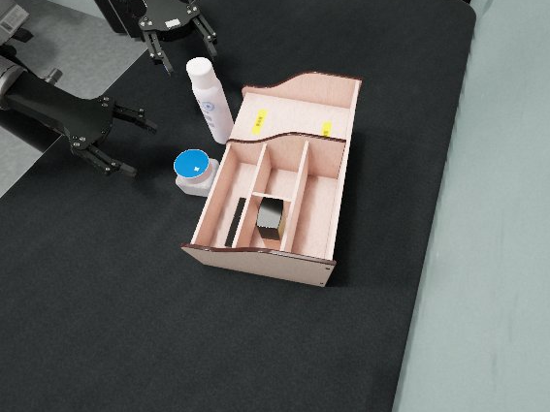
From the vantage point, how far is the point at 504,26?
445 mm

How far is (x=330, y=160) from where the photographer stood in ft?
1.260

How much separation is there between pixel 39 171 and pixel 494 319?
70.3 centimetres

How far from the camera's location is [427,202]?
437 millimetres

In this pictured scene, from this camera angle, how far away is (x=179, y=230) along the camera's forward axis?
0.461m

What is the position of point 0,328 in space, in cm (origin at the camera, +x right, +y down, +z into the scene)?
(-37.2, 17.3, 42.3)

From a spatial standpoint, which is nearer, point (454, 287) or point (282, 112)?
point (454, 287)

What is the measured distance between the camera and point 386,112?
0.531 metres

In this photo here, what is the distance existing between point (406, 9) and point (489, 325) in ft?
2.556

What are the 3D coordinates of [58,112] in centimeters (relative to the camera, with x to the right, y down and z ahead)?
(-26.3, -11.4, 38.7)

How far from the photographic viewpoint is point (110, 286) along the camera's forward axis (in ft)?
1.418

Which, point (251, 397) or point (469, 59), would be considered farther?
point (469, 59)

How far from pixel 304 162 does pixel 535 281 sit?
259 mm

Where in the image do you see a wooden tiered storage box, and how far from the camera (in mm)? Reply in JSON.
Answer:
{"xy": [270, 157], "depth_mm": 418}

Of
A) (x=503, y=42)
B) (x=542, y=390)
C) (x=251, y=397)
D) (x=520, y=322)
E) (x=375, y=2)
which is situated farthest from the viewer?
(x=375, y=2)

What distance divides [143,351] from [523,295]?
0.445 m

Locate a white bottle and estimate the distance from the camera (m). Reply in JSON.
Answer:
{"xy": [220, 128], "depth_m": 0.490}

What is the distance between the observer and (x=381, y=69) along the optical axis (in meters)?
0.586

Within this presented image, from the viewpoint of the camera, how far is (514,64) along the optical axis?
1.151ft
